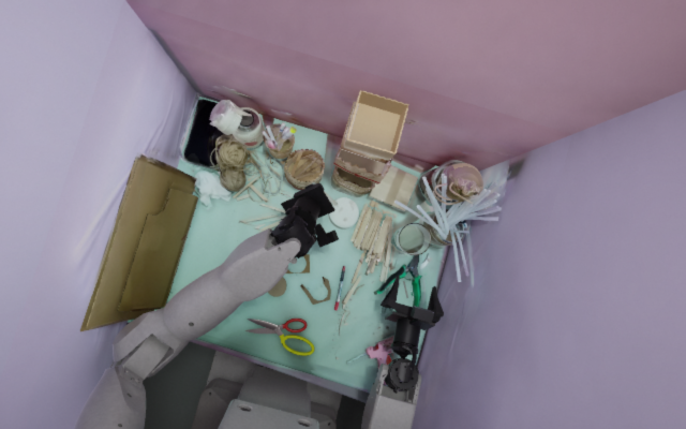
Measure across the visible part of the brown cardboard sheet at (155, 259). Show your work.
Actual span ≈ 30.5 cm
Edge pixels: (140, 310), (178, 189)
Span in the image = √((178 - 140)² + (310 - 189)²) = 127 px
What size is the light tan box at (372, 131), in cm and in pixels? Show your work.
Actual span ≈ 12.7 cm
Edge pixels: (365, 157), (383, 96)
Span in the image = √((383 - 365)² + (157 - 96)²) = 64 px
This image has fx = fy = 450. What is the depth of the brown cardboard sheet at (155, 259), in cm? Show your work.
Distance = focal length · actual span / span in the image = 450 · 30.5 / 127 = 108.1 cm
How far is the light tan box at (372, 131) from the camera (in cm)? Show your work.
Distance = focal length · actual span / span in the image = 450 · 12.7 / 64 = 89.3 cm
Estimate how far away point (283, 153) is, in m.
1.156
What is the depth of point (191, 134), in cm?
118.5
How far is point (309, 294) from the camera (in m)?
1.214
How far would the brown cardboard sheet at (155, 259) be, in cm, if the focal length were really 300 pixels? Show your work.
Distance = focal length · actual span / span in the image = 300 · 30.5 / 127 = 72.0 cm
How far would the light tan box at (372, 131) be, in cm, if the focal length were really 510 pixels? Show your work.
Distance = focal length · actual span / span in the image = 510 · 12.7 / 64 = 101.2 cm
